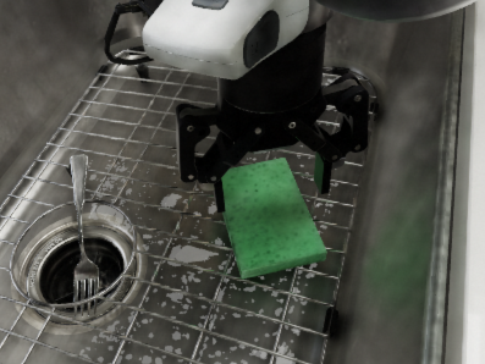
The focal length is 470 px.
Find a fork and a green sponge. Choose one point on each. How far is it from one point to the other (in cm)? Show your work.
Fork: at (83, 268), depth: about 47.7 cm
Green sponge: at (253, 191), depth: about 45.6 cm
Gap in the image plane: about 18.6 cm
Depth gap = 47.7 - 45.6 = 2.1 cm
Total distance = sqrt(gap in the image plane^2 + depth gap^2) = sqrt(18.6^2 + 2.1^2) = 18.7 cm
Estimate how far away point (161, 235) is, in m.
0.495
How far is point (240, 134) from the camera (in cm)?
35.9
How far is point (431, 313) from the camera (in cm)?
17.8
